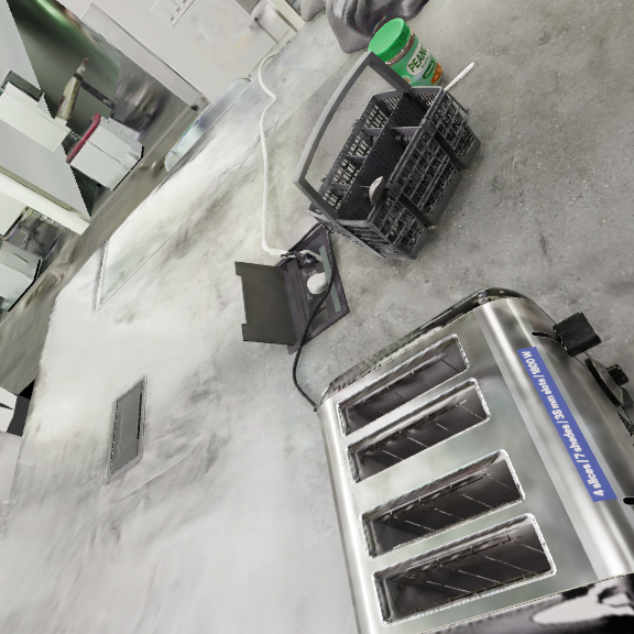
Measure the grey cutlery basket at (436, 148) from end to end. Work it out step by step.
Physical size ≈ 24.2 cm
Endpoints: (341, 235), (425, 85)
Size in pixels = √((425 − 341)² + (235 − 85)²) = 172 px
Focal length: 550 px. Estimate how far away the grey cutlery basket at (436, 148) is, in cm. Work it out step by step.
Depth = focal length × physical size / size in pixels = 550 × 24.2 / 172 = 77.4 cm
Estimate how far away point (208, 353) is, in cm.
112.8
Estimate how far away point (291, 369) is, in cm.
91.6
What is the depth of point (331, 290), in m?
0.94
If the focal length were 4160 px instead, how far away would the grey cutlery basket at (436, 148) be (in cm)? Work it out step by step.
Depth = focal length × physical size / size in pixels = 4160 × 24.2 / 172 = 585.3 cm
